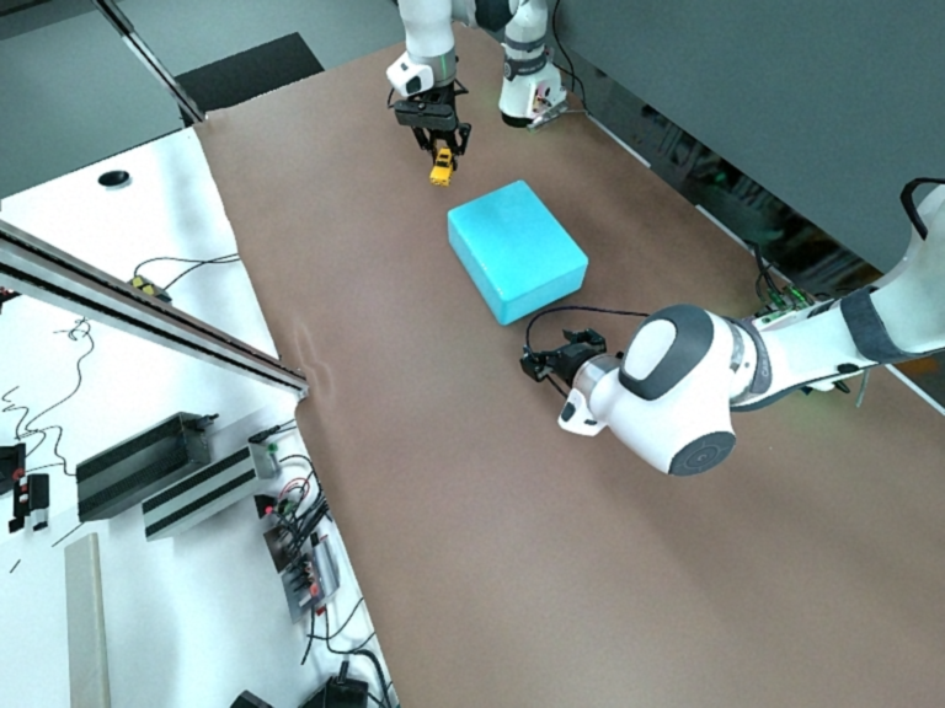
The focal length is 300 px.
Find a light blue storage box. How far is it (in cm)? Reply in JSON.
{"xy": [500, 256], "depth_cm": 69.7}
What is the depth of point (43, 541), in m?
0.641
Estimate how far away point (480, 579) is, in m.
0.560
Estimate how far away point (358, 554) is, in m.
0.586
